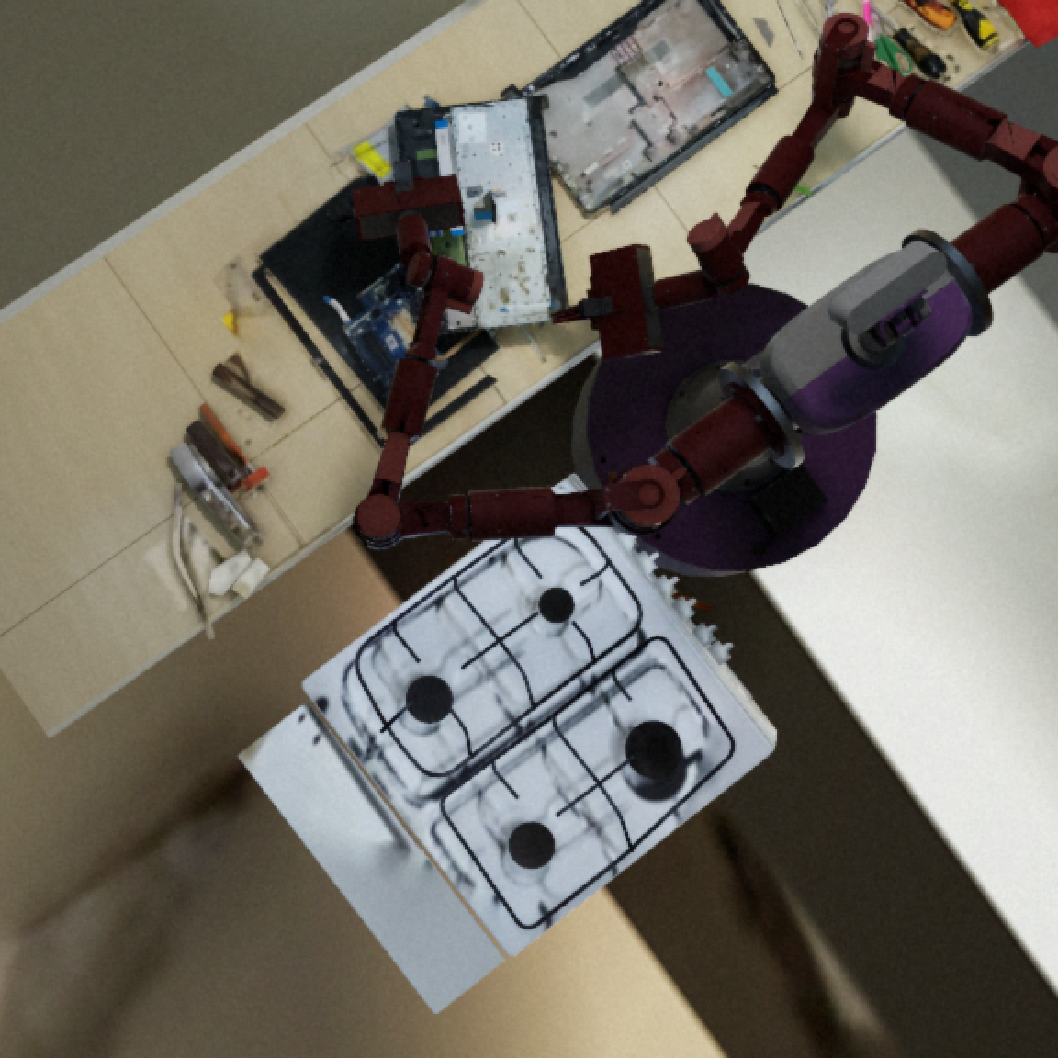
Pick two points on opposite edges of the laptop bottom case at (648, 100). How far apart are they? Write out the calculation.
Physical span ~ 22.2 cm
Endpoints: (602, 36), (683, 148)
Span in the image = sqrt((683 - 602)**2 + (148 - 36)**2) = 138 px
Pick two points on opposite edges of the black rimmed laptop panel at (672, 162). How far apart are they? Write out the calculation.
Physical span ~ 33.7 cm
Endpoints: (609, 209), (776, 87)
Span in the image = sqrt((776 - 609)**2 + (209 - 87)**2) = 207 px
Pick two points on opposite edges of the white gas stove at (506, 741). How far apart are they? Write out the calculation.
Physical span ~ 59.8 cm
Endpoints: (404, 822), (692, 598)
Span in the image = sqrt((692 - 404)**2 + (822 - 598)**2) = 365 px
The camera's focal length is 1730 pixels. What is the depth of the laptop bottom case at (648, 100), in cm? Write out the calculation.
Distance from the camera = focal length * physical span / span in the image = 1730 * 22.2 / 138 = 278.3 cm
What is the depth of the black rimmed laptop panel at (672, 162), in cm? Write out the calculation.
Distance from the camera = focal length * physical span / span in the image = 1730 * 33.7 / 207 = 281.6 cm
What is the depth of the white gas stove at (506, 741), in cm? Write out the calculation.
Distance from the camera = focal length * physical span / span in the image = 1730 * 59.8 / 365 = 283.4 cm
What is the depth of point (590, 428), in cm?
332.5
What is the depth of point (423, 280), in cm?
247.1
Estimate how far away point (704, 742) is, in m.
2.81
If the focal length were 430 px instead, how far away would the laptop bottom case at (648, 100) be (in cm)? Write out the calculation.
Distance from the camera = focal length * physical span / span in the image = 430 * 22.2 / 138 = 69.2 cm
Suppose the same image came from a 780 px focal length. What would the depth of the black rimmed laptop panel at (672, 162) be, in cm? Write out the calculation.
Distance from the camera = focal length * physical span / span in the image = 780 * 33.7 / 207 = 127.0 cm
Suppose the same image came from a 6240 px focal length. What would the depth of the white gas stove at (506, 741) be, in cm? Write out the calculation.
Distance from the camera = focal length * physical span / span in the image = 6240 * 59.8 / 365 = 1022.3 cm
